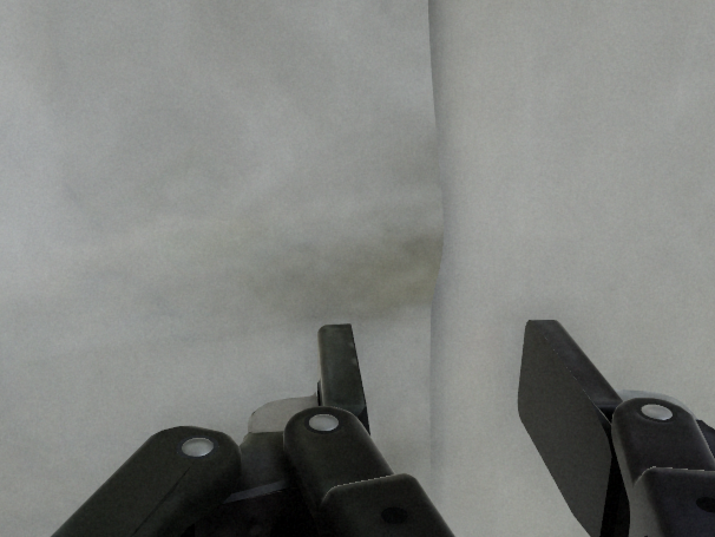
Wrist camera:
Prompt: For the point at 629,241 and the point at 135,115, how much farther from the camera is the first?
Response: 0.028 metres

Prompt: From the camera's point of view, is the point at 72,345 more than 0.24 metres away?
Response: No

Prompt: Quick one: depth of the point at 476,154?
Response: 0.191 metres

